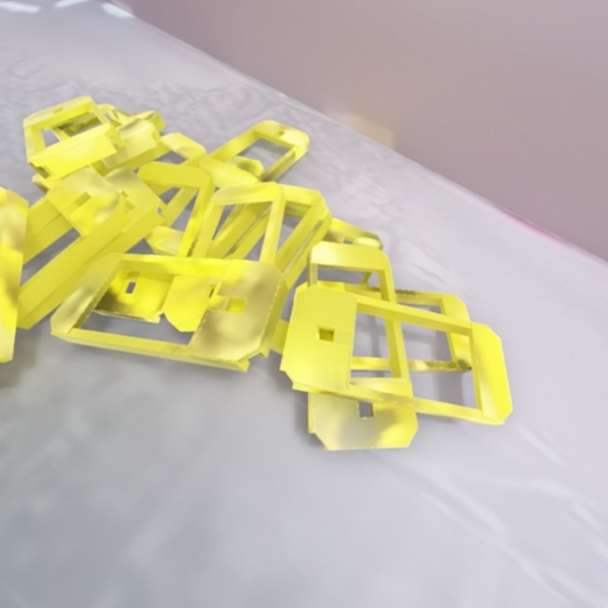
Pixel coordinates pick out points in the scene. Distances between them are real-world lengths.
Point column 104, row 133 and point column 402, row 399 sit about 12 cm from each other.
Point column 402, row 399 appears at a camera distance of 7 cm.
Measured from the camera, the farther of point column 102, row 164 and point column 10, row 345 is point column 102, row 164.
Judging by eye, point column 458, row 417 is 7 cm from the camera.
The z-distance from the camera to point column 104, row 133 is 10 cm.
The camera's distance to point column 310, row 296 comes out to 8 cm.
